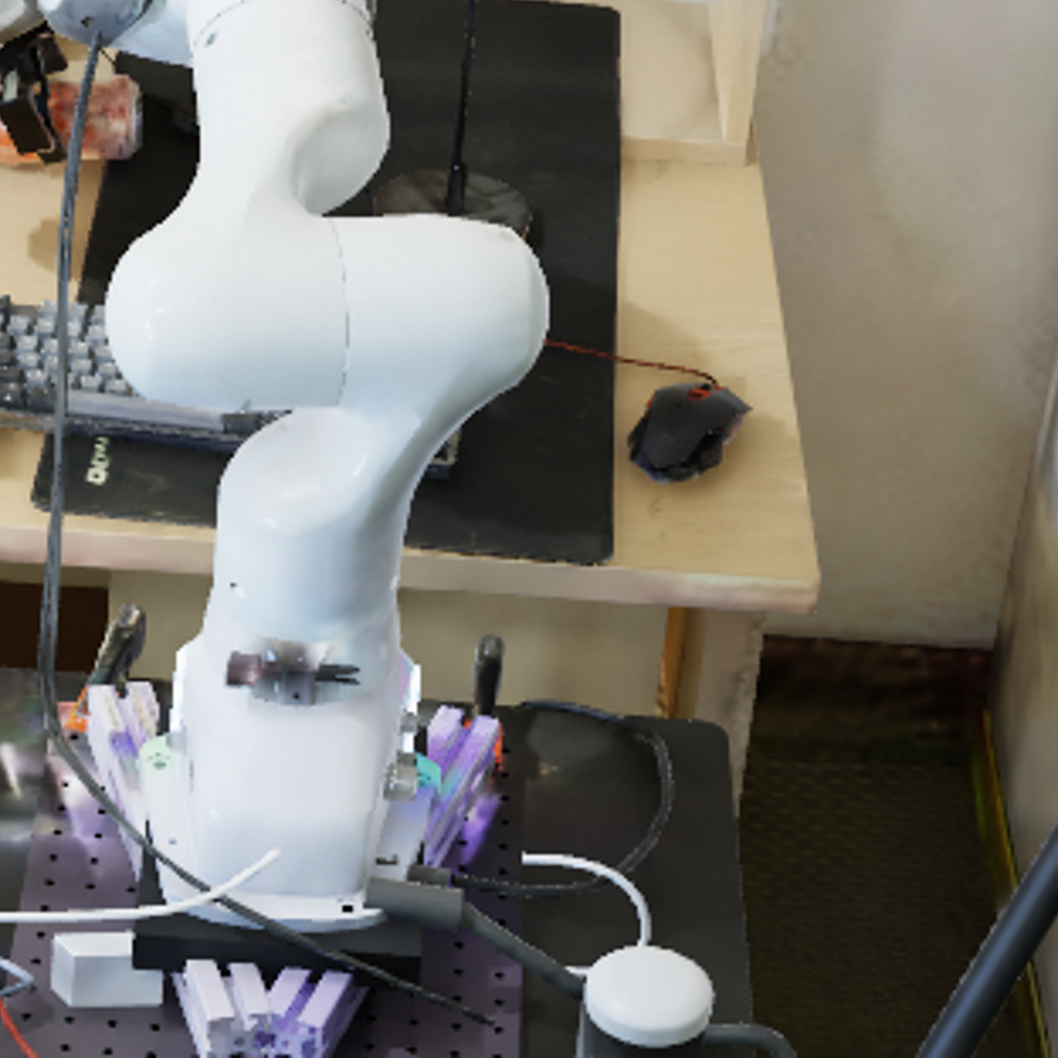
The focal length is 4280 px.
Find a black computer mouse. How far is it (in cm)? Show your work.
Pixel: (669, 435)
Opposite edges: (647, 410), (721, 451)
Size in pixels = sqrt((721 - 647)**2 + (451 - 410)**2) = 85 px
Real size ~ 6.1 cm
Distance from the camera = focal length * real size / size in pixels = 4280 * 6.1 / 85 = 307.2 cm
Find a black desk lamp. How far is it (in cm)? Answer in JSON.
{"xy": [500, 205], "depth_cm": 329.9}
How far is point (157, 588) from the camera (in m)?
3.175
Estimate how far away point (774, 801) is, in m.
4.016
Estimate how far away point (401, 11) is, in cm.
356.6
